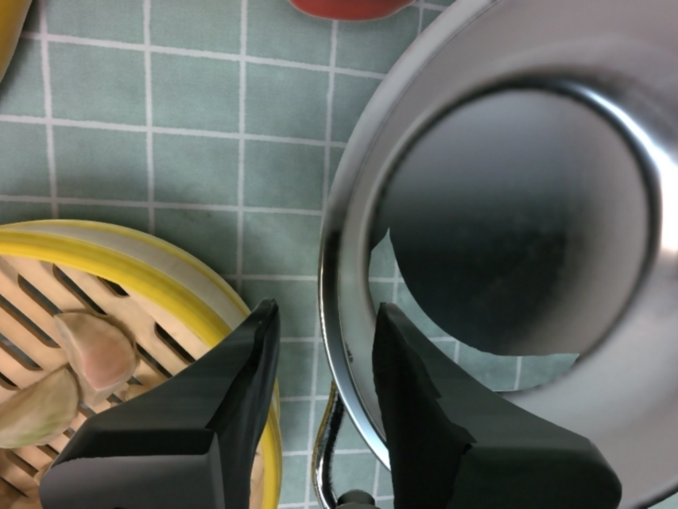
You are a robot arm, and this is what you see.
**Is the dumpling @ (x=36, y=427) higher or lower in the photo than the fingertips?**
lower

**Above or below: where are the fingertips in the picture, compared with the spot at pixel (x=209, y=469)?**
above

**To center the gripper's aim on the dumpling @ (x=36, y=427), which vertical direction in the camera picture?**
down

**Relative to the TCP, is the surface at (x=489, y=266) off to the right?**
yes

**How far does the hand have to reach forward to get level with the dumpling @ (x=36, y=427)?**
approx. 1.9 centimeters

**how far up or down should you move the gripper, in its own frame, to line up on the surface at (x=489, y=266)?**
3.7 centimeters down

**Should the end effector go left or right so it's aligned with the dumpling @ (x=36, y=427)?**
left

